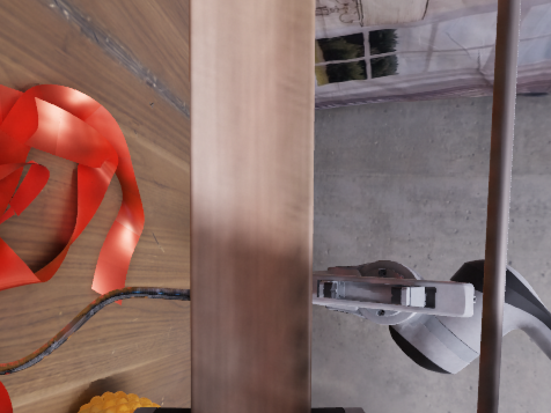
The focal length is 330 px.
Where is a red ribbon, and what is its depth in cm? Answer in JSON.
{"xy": [101, 150], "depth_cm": 31.9}
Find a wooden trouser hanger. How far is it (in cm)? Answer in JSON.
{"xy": [272, 297], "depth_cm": 7.3}
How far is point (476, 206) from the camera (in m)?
0.87
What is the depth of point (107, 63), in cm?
34.6
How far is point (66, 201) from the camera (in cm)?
31.6
